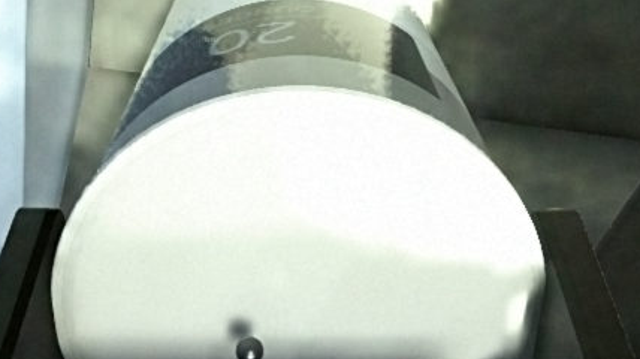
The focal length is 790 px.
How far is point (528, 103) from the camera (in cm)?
34.7
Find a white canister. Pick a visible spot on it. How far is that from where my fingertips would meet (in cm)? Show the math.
Where the fingertips would meet: at (297, 205), depth ≈ 13.8 cm
White canister: at (377, 304), depth ≈ 11.9 cm
Forward = object depth - fingertip depth = 11.9 - 13.8 = -1.9 cm
Right of the fingertips ≈ 1.2 cm
Down from the fingertips ≈ 1.3 cm
Distance = sqrt(forward^2 + right^2 + down^2) = sqrt((-1.9)^2 + 1.2^2 + 1.3^2) = 2.6 cm
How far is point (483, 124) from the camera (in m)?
0.348
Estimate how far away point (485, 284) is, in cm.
11.8
